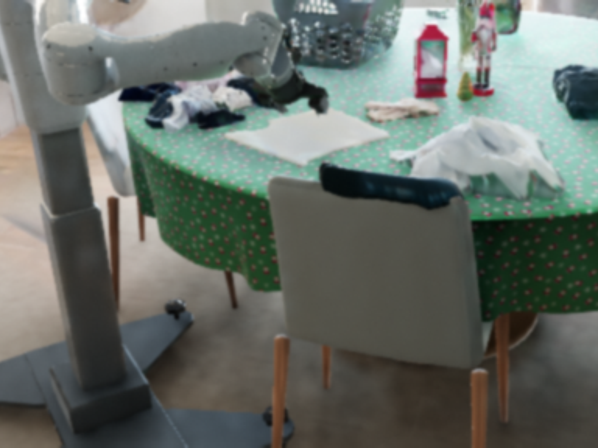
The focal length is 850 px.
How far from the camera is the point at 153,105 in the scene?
7.403 ft

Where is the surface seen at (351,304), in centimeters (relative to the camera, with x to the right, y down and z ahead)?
(10.8, 16.5, 175.9)

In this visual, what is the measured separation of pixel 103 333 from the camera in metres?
2.15

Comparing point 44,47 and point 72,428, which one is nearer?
point 44,47

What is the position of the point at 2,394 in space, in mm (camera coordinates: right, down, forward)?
(-799, 460, 2337)

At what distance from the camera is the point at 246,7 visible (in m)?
3.50

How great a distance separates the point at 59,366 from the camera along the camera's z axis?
2.30 m

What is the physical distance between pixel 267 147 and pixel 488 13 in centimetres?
70.0

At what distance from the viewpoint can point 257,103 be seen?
7.405ft

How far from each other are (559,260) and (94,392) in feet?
3.96

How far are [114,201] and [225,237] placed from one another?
0.81m

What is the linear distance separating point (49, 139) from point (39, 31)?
478 millimetres

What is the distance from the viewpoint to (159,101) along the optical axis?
223.4 centimetres

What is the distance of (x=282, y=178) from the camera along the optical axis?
1.61m

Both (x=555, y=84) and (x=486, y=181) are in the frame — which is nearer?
(x=486, y=181)

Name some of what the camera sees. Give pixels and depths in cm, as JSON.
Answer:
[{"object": "dark garment", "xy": [343, 187], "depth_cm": 155.0}, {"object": "crumpled white shirt", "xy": [514, 165], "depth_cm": 168.3}, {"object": "flat white garment", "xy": [279, 139], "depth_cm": 203.0}, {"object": "grey laundry basket", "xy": [348, 10], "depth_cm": 241.0}, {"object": "chair", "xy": [388, 291], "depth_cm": 169.6}]

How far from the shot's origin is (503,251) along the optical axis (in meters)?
1.68

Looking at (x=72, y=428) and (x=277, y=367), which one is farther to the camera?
(x=72, y=428)
